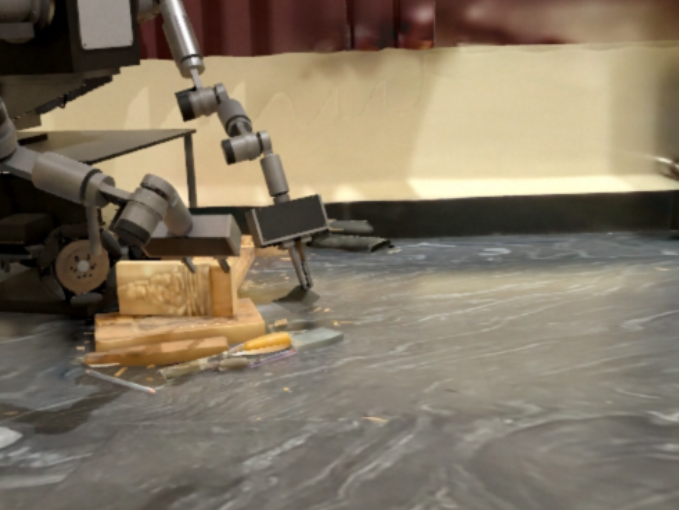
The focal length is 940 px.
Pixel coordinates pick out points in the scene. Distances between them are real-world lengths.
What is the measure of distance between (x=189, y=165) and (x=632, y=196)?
1148 millimetres

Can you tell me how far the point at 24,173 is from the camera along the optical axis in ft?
4.709

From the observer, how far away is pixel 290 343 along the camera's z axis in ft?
5.532

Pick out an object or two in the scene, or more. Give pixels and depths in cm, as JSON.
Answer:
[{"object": "light wooden carving block", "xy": [182, 297], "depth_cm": 178.4}, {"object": "light wooden carved panel", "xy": [153, 326], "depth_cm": 174.6}, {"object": "grey whetstone", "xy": [315, 338], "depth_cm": 170.8}, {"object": "chisel", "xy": [265, 347], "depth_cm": 166.5}]

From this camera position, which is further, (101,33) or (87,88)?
(87,88)

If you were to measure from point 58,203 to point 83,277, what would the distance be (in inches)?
8.24

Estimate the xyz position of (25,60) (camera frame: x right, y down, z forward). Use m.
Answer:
(-0.618, -0.383, 1.834)

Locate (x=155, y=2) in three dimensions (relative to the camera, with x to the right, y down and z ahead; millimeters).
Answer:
(-441, -607, 2244)

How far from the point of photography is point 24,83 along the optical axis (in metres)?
1.936

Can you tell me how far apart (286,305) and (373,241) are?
1.554ft

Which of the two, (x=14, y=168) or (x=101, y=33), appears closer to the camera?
(x=14, y=168)

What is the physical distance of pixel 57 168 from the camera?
140.4 cm

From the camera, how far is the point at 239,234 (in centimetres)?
156.7

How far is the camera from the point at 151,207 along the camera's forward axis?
1.361m

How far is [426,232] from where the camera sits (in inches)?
98.60

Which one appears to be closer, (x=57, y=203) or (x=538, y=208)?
(x=57, y=203)

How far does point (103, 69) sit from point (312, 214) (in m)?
0.531

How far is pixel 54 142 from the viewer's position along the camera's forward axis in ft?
6.765
